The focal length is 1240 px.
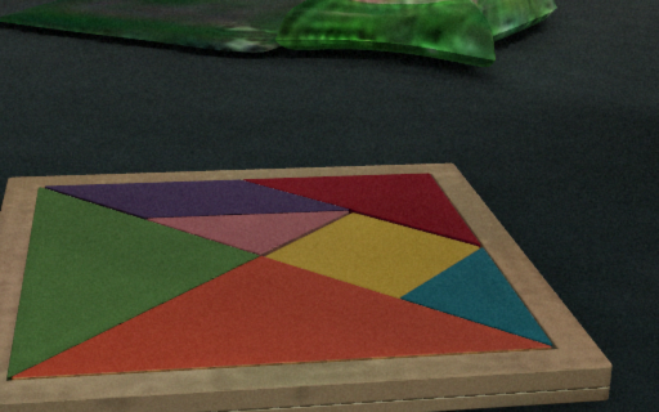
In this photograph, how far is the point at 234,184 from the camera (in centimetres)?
31.8

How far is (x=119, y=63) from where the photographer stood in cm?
46.3

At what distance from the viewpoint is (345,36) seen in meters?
0.472

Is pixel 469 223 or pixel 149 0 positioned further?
pixel 149 0

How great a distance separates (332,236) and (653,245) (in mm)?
81

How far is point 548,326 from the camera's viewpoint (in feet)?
0.804

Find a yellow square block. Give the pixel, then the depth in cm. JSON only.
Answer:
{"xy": [395, 251], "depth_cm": 27.9}

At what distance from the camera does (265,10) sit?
531 mm

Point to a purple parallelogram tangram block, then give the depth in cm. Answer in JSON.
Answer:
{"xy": [128, 198], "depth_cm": 30.7}

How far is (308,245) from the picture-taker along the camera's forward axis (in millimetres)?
281

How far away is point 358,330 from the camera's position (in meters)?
0.241

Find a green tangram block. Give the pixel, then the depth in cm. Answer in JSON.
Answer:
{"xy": [137, 263], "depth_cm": 26.9}

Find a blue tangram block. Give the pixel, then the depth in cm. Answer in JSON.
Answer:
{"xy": [471, 299], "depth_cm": 25.6}

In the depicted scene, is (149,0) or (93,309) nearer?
(93,309)

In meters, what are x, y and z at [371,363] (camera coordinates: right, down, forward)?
(0.008, 0.029, 0.229)

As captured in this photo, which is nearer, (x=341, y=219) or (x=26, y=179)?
(x=341, y=219)

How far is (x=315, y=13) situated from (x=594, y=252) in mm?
203

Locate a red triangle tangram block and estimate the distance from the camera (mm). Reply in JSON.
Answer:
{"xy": [390, 202], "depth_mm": 308}

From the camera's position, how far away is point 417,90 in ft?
1.431

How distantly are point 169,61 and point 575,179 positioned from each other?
181 mm

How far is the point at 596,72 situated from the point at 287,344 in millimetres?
266

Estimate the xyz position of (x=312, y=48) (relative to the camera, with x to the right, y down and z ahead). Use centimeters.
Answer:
(-0.7, -6.0, 47.7)

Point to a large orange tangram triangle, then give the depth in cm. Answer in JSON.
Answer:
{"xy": [341, 319], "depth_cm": 24.5}
